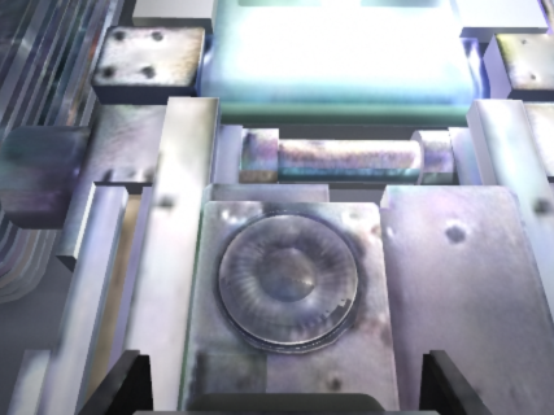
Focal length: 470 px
Compare the depth of the surface at (369, 391) and the surface at (421, 199). Which is farther?
The surface at (421, 199) is further away.
Work out how far the grey round disc near (267, 288) is from the camera's viewpoint.
Around 15.1 cm.
Order the surface at (7, 293) and the surface at (500, 271) by distance to the camera: which is closest?
The surface at (500, 271), it seems.
I'd like to know the distance between the grey round disc near (267, 288) and the surface at (500, 271).
Somewhere around 8.3 cm.
What is the direct line distance between the surface at (283, 367) and the surface at (421, 199)?
About 8.5 cm apart.
